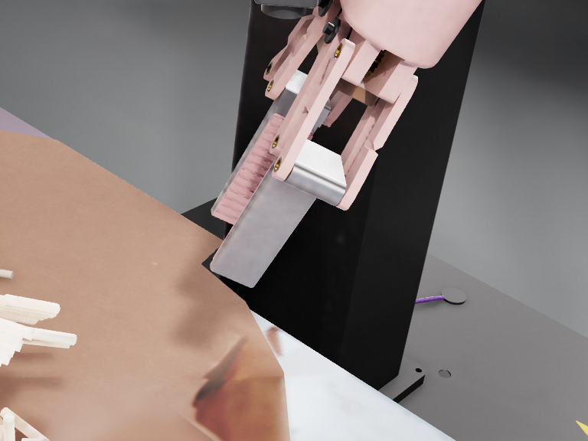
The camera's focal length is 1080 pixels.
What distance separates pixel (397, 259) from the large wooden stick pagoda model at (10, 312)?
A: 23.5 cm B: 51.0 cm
B: 51.0 cm
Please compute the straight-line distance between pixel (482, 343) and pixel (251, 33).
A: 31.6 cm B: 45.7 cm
B: 45.7 cm
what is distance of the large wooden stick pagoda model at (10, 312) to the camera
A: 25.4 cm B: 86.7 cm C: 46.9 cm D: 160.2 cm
C: 46.9 cm
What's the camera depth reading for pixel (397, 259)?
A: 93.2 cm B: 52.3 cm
A: 93.2 cm
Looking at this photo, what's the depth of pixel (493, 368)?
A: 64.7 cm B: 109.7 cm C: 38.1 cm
B: 109.7 cm
